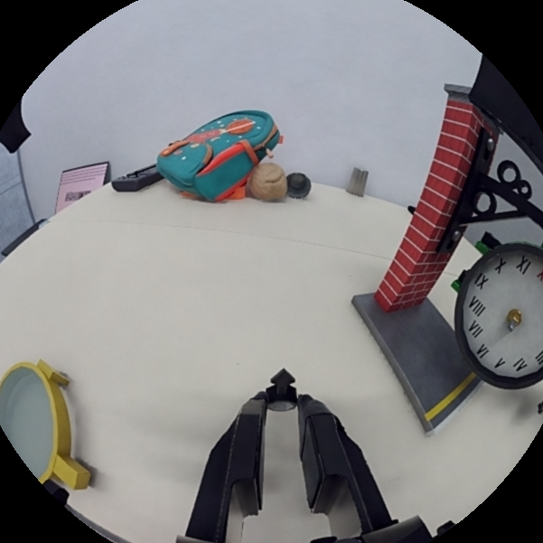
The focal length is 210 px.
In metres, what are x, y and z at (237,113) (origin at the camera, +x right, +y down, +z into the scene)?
(-0.087, -0.403, 0.433)

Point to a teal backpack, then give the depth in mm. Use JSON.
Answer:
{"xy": [216, 153], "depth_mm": 354}

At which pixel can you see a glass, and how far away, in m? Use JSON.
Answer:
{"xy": [53, 376], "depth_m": 0.078}

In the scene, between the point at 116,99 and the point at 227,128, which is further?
the point at 116,99

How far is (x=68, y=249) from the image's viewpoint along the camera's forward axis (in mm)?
216

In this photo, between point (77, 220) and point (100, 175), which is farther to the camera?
point (100, 175)

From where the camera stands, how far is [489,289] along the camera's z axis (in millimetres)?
89

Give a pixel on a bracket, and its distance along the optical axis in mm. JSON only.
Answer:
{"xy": [465, 208], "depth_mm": 115}

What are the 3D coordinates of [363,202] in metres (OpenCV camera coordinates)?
(0.255, -0.192, 0.531)

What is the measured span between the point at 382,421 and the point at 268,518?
0.332 ft

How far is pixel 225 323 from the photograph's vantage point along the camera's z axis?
6.66 inches

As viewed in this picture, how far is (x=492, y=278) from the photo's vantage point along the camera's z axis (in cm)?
8.6

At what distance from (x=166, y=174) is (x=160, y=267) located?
0.290m

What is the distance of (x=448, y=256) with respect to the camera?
0.519 feet

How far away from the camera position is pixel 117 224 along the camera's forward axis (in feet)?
0.929

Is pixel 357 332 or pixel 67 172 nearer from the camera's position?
pixel 357 332

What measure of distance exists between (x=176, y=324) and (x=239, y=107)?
2.058ft

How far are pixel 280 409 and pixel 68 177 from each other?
1156 millimetres

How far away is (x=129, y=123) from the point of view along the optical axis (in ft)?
1.653

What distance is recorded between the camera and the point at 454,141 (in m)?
0.090

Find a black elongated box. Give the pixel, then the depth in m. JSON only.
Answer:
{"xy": [144, 179], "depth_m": 0.413}
